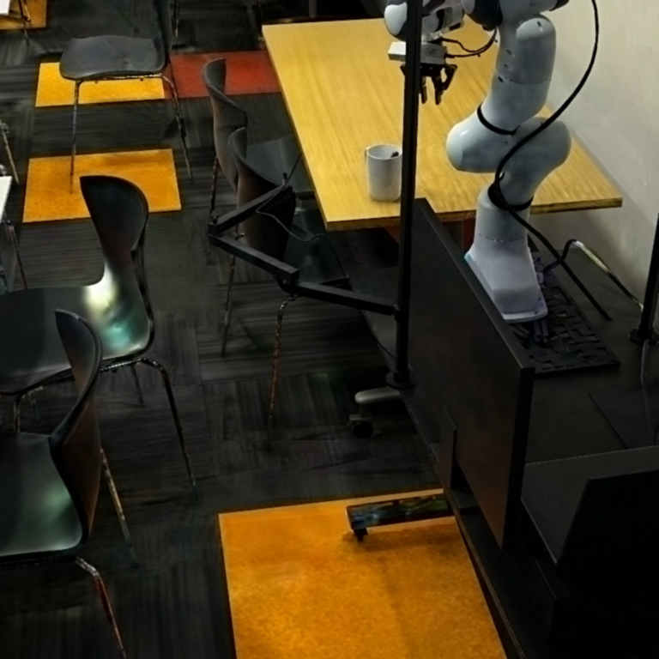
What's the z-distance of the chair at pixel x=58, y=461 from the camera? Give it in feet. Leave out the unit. 7.1
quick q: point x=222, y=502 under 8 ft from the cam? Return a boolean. false
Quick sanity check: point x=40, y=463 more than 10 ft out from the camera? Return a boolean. false
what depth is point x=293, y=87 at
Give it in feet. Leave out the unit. 11.9
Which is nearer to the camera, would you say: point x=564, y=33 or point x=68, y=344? point x=68, y=344
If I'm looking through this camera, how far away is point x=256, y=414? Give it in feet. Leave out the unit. 11.5
